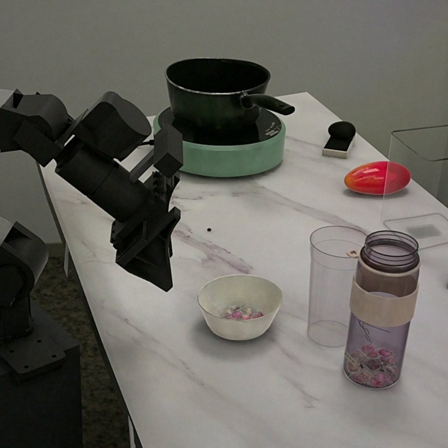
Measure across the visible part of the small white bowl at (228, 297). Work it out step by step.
Real size ≈ 11.1 cm
Opposite edges: (200, 307), (279, 307)
Apparent size = 279 - 200 = 79 px
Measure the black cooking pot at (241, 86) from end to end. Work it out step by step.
Real size ≈ 18.5 cm
Opposite edges: (170, 103), (267, 84)
Apparent size = √((267 - 170)² + (103 - 84)²) = 99 px
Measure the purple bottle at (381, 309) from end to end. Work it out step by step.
Real size ≈ 20.5 cm
Opposite edges: (379, 388), (384, 230)
Apparent size = √((384 - 379)² + (388 - 230)²) = 158 px
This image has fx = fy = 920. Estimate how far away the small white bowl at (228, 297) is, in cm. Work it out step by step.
Distance = focal length · real size / apparent size = 920 · 11.1 / 79 = 129.3 cm
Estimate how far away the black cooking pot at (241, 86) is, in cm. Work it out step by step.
Distance = focal length · real size / apparent size = 920 · 18.5 / 99 = 171.9 cm
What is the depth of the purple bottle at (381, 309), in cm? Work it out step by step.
Distance = focal length · real size / apparent size = 920 · 20.5 / 158 = 119.4 cm
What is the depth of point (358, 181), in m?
1.669
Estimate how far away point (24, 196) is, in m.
2.868
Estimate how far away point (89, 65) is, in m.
2.706
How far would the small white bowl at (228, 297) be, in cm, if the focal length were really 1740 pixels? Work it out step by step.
Distance = focal length · real size / apparent size = 1740 · 11.1 / 79 = 244.5 cm
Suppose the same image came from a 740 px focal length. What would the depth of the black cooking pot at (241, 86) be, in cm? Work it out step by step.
Distance = focal length · real size / apparent size = 740 · 18.5 / 99 = 138.3 cm
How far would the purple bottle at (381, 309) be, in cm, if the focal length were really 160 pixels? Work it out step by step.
Distance = focal length · real size / apparent size = 160 · 20.5 / 158 = 20.8 cm
